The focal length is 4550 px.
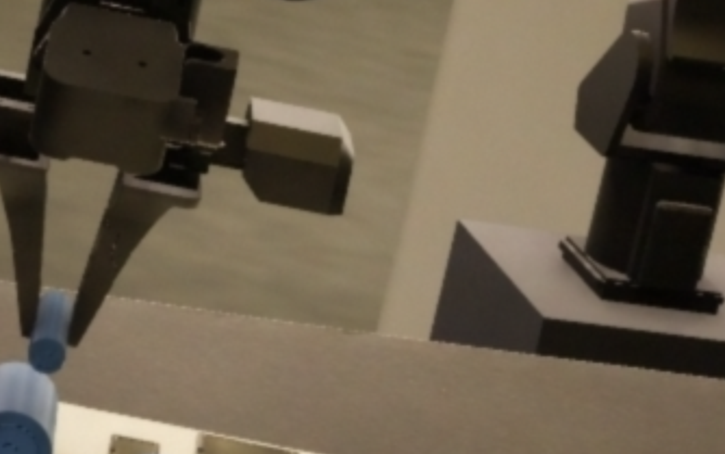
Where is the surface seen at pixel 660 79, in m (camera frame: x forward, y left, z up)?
(2.077, -0.136, 0.067)

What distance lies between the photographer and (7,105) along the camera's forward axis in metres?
1.641

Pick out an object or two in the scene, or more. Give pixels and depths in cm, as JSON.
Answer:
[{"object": "large blue cylinder", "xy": [24, 394], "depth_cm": 168.4}]

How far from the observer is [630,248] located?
2.128 m

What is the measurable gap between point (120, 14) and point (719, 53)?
1.702 ft

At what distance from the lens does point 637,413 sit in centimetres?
196.1

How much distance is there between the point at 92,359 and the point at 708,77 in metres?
0.366

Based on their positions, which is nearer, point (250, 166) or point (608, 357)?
point (250, 166)

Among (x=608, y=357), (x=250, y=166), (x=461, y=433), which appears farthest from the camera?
(x=608, y=357)

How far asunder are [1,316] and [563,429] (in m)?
0.241

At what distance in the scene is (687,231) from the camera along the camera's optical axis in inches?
83.34

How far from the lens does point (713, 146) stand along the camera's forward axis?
214.7cm

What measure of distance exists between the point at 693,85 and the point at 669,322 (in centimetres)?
11.3

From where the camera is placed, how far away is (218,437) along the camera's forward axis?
1.724 meters

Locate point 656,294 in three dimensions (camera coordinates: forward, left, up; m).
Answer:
(2.128, -0.137, -0.031)

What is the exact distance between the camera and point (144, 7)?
1.630 metres

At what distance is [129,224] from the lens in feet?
5.445

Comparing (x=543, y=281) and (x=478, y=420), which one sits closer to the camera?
(x=478, y=420)
